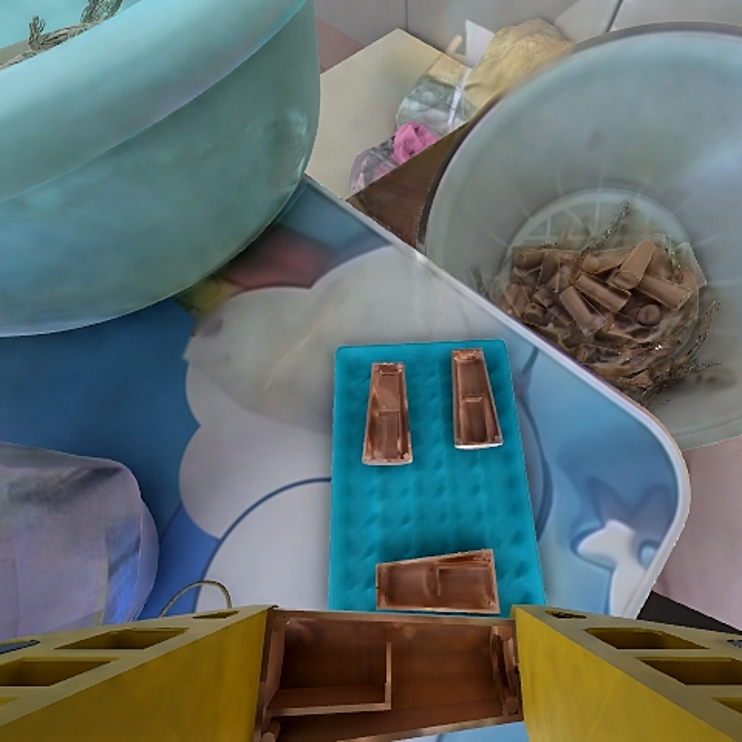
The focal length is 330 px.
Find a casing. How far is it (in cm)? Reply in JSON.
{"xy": [345, 654], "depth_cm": 6.8}
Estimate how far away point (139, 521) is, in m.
0.127
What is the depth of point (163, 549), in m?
0.150
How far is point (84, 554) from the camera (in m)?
0.103
